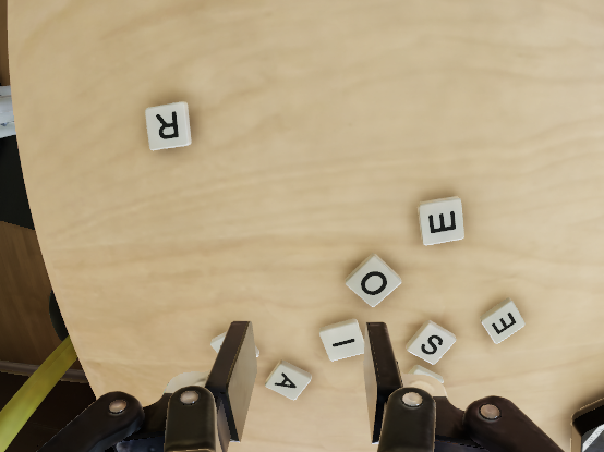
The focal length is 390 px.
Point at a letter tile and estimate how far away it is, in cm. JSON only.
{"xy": [291, 386], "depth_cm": 19.7}
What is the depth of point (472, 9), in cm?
12.6
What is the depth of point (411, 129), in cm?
14.8
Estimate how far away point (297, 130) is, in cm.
15.0
